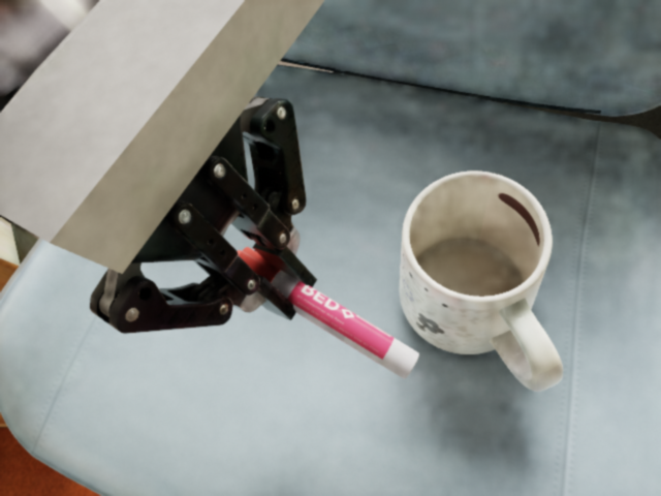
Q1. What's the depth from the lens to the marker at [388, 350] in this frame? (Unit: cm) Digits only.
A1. 29.0

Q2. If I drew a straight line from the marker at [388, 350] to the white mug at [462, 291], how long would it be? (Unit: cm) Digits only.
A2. 13.7

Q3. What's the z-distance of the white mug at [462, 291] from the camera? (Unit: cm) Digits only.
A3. 40.6

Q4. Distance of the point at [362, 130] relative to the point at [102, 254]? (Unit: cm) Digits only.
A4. 38.3

